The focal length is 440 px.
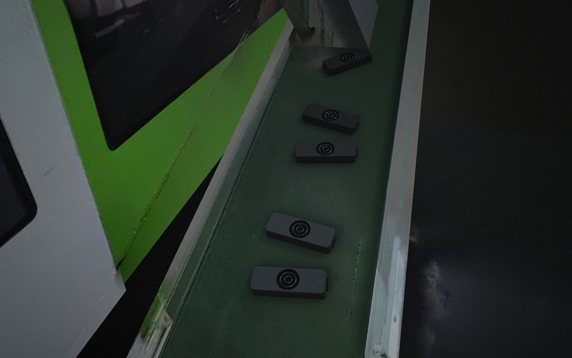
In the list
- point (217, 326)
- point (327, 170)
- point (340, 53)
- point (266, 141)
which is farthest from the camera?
point (340, 53)

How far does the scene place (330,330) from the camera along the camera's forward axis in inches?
26.66

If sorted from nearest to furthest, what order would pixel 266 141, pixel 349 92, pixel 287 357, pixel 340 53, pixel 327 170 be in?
pixel 287 357
pixel 327 170
pixel 266 141
pixel 349 92
pixel 340 53

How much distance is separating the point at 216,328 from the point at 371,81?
676mm

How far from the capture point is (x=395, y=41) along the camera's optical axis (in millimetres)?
1158

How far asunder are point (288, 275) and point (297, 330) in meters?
0.088

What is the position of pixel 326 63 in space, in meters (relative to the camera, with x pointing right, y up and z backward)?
(0.100, 0.285, -1.090)

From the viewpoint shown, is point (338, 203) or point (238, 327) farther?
point (338, 203)

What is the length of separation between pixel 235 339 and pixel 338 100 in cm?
59.0

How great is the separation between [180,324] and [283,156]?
0.392m

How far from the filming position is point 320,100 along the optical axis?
1.034 m

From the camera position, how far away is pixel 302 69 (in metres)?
1.121

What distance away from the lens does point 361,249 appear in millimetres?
765

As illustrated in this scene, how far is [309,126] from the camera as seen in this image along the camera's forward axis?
97.9 centimetres

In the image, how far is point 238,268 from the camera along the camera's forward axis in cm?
76.4

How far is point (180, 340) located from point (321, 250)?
0.891ft

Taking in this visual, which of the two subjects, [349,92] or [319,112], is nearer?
[319,112]

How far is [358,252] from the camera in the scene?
761 mm

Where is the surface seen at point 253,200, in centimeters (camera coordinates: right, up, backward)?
(-6.3, -4.2, -85.8)

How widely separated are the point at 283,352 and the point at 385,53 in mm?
788

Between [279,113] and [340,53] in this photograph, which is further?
[340,53]

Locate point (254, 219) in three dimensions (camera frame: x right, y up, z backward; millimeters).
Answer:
(-59, -76, -829)

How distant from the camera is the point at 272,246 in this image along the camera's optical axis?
786 millimetres
